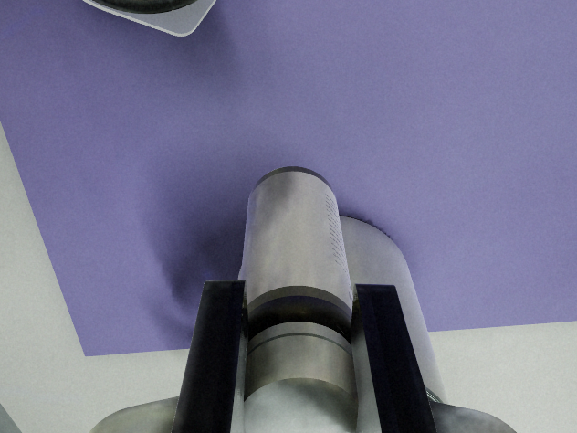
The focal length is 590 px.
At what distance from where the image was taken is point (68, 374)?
324 mm

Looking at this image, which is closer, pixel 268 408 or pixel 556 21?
pixel 268 408

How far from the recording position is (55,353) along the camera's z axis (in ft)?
1.038

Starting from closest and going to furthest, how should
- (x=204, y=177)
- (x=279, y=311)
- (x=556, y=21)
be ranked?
(x=279, y=311)
(x=556, y=21)
(x=204, y=177)

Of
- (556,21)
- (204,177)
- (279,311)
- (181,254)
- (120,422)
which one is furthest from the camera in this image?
(181,254)

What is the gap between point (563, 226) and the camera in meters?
0.273

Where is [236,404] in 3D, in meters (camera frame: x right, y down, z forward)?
(-0.007, 0.026, 0.082)

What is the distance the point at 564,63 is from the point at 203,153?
152 millimetres

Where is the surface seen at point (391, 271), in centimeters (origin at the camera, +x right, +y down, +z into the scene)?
(4.2, 2.3, 24.2)

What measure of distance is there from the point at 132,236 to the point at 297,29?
0.399 feet

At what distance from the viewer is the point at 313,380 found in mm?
92

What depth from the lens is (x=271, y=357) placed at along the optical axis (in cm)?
9.7

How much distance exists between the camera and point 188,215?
0.888 ft

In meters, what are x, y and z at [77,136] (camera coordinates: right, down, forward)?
(-0.091, -0.034, 0.252)

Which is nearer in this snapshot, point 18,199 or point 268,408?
point 268,408

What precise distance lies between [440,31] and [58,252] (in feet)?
0.648

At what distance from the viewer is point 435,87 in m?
0.241

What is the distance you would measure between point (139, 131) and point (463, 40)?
13.7 cm

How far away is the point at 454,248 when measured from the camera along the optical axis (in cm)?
27.9

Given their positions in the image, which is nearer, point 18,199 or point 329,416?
point 329,416

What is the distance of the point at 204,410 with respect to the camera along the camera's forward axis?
0.076m

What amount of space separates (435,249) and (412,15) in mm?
109

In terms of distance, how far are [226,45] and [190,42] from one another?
0.014 meters
